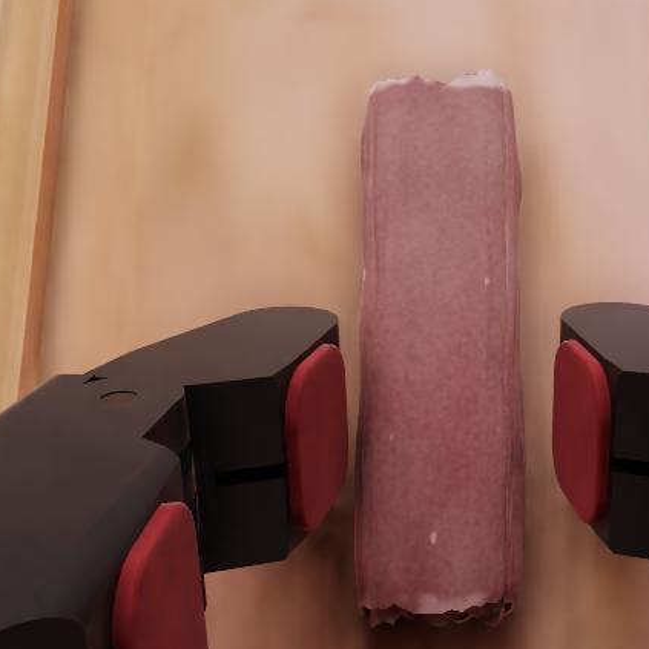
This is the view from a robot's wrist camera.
the red sanding block at (x=418, y=276) width estimate: 38 mm
length (the red sanding block at (x=418, y=276)): 130 mm
